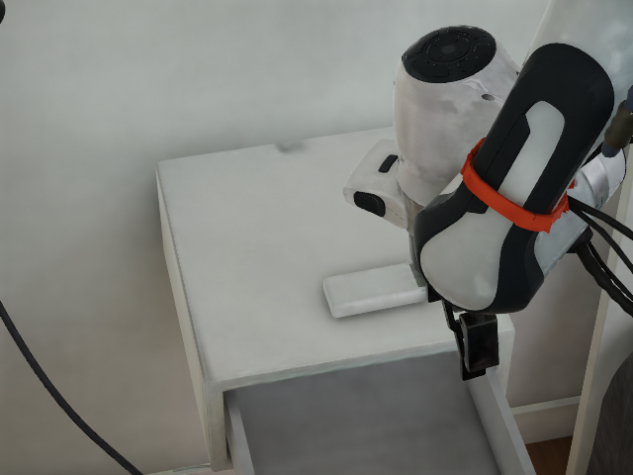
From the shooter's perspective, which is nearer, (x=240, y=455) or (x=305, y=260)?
(x=240, y=455)

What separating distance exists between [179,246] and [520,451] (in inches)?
15.78

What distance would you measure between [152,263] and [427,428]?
404 mm

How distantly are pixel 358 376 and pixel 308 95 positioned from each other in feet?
0.993

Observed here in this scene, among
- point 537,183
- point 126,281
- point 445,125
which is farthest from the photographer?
point 126,281

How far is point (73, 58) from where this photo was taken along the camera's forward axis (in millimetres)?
1516

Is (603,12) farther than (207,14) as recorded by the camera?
No

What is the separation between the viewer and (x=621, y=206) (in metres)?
1.653

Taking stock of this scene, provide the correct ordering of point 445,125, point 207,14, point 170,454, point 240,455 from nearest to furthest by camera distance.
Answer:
point 445,125, point 240,455, point 207,14, point 170,454

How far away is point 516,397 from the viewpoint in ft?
6.874

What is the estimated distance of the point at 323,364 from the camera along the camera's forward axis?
56.92 inches

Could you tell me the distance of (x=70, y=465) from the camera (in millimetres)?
1980

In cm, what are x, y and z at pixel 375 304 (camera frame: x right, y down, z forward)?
(5.7, 6.5, 147.9)

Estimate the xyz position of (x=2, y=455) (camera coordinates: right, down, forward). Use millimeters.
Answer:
(-399, 277, 1934)

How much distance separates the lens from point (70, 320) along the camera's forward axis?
5.854 feet

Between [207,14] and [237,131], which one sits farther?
[237,131]

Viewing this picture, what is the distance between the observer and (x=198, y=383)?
1512mm

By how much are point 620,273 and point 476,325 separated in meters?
0.515

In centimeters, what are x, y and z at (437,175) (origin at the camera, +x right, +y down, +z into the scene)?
(9.1, -4.7, 114.9)

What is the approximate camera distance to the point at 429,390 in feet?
5.137

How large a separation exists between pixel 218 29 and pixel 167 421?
0.626m

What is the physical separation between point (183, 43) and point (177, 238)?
0.652ft

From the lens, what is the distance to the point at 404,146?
1.149m
